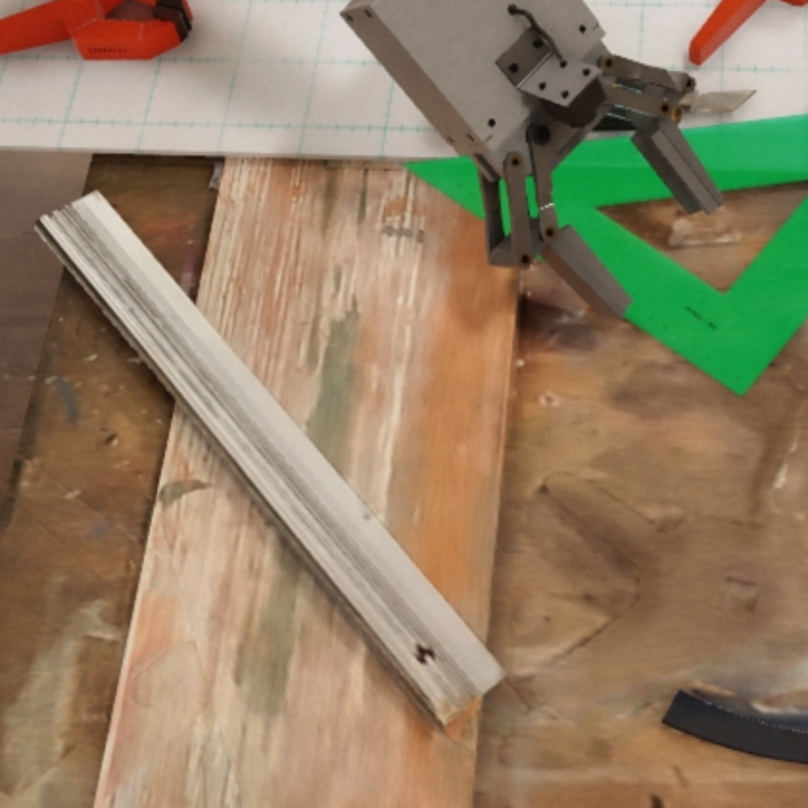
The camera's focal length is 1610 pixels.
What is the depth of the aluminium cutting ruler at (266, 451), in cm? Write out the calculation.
Physical span ≈ 4.1 cm
Opposite edges: (238, 475), (297, 427)
Span in pixels = √((297 - 238)² + (475 - 427)²) = 76 px
Depth = focal length · physical span / span in pixels = 1610 · 4.1 / 76 = 86.9 cm
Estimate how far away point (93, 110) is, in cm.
98.2
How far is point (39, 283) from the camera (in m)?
1.793
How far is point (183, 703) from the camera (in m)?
0.798
